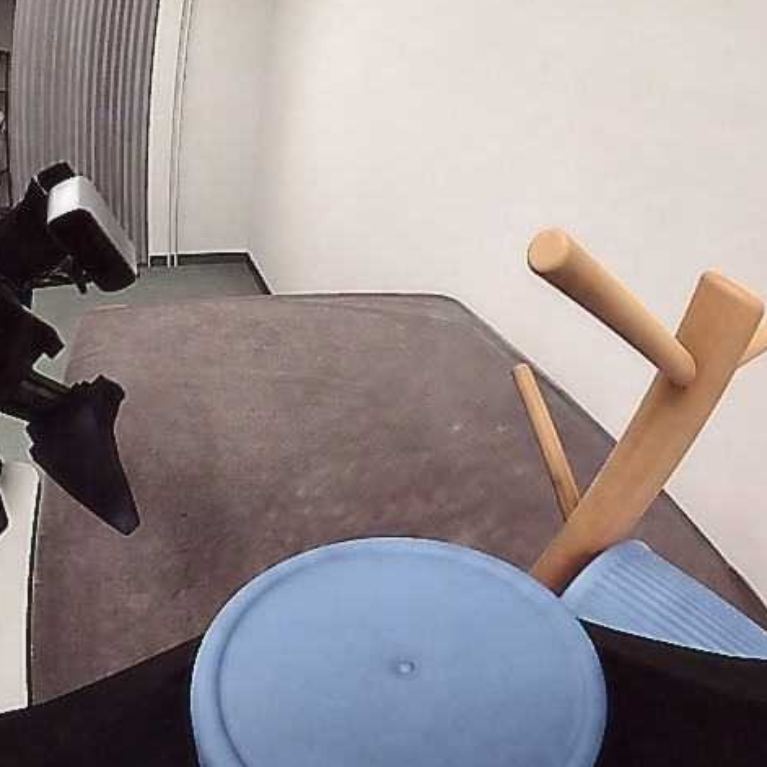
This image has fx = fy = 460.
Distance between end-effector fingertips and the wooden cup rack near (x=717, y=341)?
4.9 inches.

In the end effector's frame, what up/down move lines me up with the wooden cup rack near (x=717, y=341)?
2.4 inches up.

